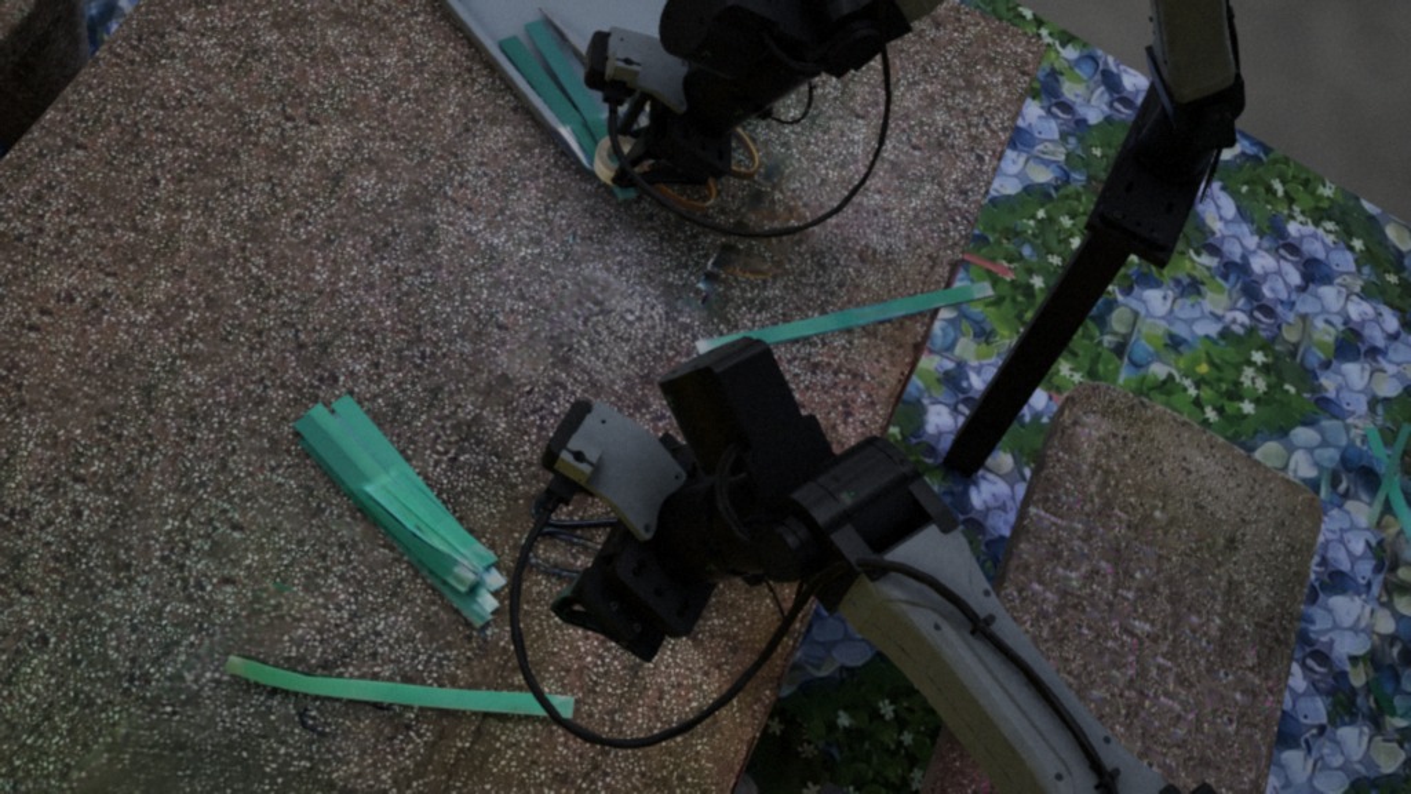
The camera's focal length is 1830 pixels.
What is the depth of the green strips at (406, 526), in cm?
144.3
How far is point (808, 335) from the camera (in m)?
1.523
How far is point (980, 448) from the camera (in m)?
2.105
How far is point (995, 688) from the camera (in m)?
0.890
